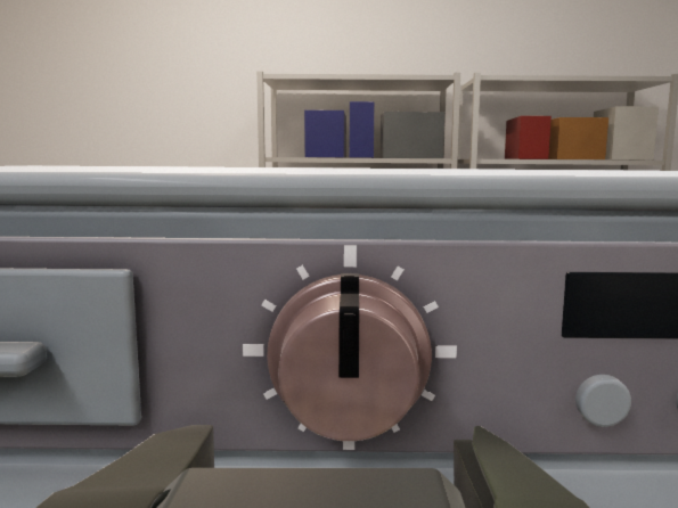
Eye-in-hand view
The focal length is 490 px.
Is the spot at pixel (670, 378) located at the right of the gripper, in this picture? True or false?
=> true
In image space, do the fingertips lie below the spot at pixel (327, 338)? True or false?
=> true
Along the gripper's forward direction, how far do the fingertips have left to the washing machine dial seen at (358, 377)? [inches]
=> around 0.9 inches
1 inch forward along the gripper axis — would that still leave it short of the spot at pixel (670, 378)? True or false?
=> true
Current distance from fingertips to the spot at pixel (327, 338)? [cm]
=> around 3.0 centimeters
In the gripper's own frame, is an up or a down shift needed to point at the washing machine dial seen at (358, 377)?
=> up
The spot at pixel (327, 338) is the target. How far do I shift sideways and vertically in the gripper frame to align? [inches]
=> 0.1 inches left / 0.8 inches up
